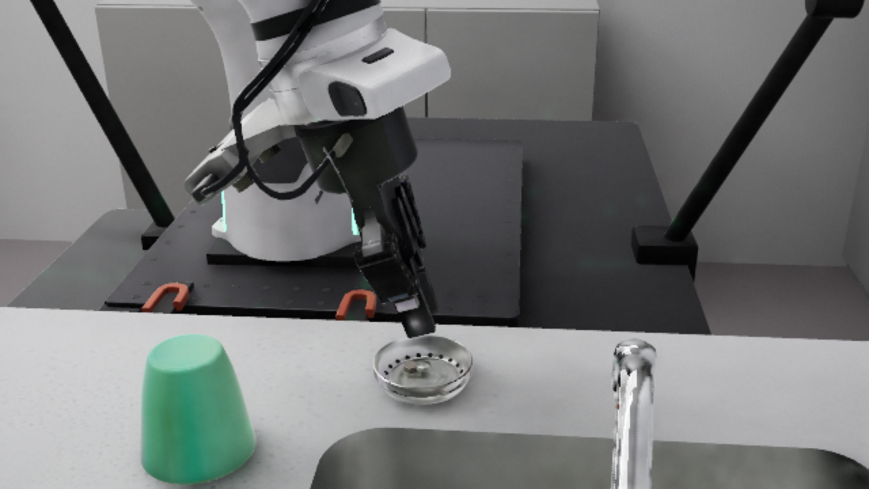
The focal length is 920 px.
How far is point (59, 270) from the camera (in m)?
1.06
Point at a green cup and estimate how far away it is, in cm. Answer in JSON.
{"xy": [178, 421], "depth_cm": 59.8}
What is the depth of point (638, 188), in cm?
129.5
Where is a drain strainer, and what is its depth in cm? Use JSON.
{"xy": [431, 370], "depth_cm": 72.8}
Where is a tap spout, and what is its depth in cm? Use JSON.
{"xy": [629, 371], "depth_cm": 47.5}
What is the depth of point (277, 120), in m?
0.63
